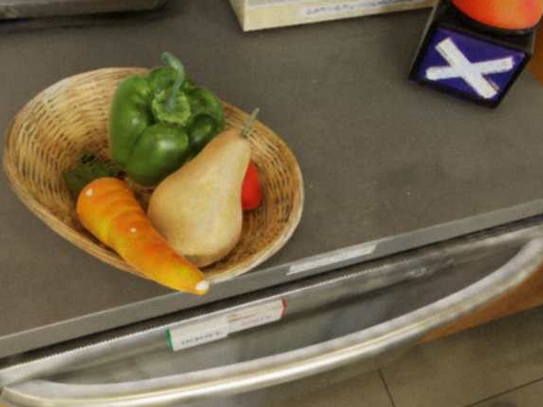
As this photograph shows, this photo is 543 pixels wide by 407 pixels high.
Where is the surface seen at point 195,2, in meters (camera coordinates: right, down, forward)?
(-0.090, -0.237, 0.525)

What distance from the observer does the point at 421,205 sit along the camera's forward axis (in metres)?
0.392

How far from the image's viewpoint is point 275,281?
374mm

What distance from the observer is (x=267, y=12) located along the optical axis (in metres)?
0.483

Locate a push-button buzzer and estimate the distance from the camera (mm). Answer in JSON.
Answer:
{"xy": [491, 39], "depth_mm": 407}

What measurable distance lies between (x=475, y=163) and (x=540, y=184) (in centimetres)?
6.2

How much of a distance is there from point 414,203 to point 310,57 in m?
0.204

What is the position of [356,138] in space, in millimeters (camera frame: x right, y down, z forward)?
(81, -63, 429)

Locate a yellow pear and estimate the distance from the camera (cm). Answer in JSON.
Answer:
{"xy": [202, 232], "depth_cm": 28.1}

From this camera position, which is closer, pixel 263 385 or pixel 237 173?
pixel 237 173

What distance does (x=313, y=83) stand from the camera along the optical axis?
466mm

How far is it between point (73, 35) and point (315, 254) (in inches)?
13.78

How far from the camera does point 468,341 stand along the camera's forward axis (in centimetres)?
121.4

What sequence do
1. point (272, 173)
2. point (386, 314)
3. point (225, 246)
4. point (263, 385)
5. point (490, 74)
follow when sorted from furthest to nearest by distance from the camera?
point (386, 314) > point (490, 74) > point (263, 385) > point (272, 173) > point (225, 246)

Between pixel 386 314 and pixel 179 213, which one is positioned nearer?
pixel 179 213

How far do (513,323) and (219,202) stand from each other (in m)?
1.250

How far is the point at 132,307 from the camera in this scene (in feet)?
1.079

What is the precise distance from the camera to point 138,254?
9.94 inches

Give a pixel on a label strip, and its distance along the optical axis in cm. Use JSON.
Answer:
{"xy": [185, 339], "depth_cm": 36.8}

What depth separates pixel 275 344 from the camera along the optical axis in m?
0.525

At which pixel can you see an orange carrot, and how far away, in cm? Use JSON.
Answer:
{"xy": [123, 214], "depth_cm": 27.7}
